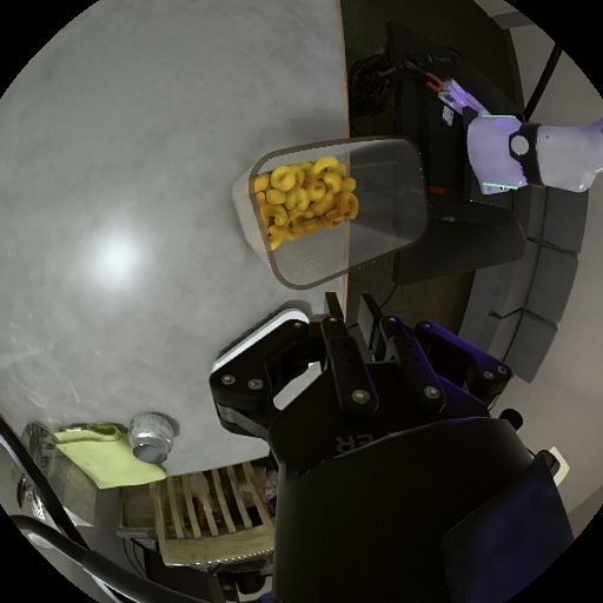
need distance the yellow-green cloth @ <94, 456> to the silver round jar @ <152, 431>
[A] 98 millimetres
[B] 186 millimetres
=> B
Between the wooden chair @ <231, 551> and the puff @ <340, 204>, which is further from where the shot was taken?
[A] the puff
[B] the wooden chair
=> B
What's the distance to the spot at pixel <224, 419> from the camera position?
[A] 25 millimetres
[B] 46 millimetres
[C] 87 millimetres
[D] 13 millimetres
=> C
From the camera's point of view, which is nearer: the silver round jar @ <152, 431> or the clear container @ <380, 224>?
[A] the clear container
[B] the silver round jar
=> A
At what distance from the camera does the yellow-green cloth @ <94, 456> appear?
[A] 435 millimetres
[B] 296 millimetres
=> B
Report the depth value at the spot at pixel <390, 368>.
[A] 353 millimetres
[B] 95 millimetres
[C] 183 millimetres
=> B
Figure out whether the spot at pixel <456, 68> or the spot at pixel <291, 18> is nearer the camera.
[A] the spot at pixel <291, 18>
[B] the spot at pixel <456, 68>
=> A
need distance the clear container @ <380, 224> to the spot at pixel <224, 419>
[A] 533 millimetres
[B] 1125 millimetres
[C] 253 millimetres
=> C
